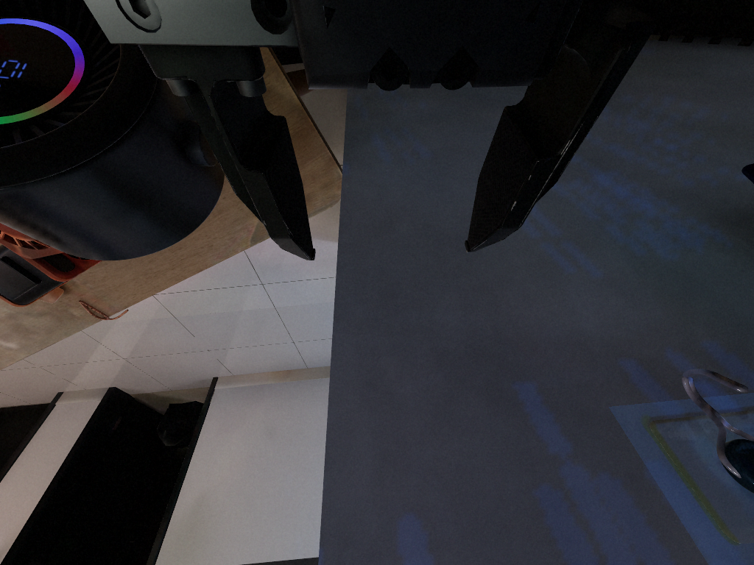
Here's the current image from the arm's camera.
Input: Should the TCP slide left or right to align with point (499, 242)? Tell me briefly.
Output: Right, no doubt.
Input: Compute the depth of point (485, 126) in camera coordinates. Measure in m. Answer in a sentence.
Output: I'd estimate 0.395 metres.
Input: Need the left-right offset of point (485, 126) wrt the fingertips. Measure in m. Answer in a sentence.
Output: I'd say 0.150 metres to the right.
